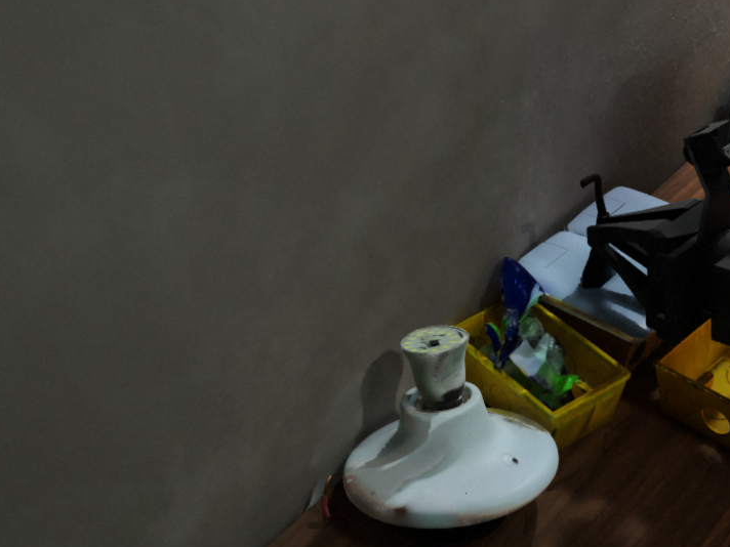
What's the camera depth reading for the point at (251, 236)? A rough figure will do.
65 centimeters.
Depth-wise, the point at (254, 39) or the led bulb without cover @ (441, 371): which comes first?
The point at (254, 39).
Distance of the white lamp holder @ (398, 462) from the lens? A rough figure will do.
77 centimeters.
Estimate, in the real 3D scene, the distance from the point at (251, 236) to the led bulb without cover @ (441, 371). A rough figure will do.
16 centimeters.
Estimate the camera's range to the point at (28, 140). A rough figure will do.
51 centimeters.
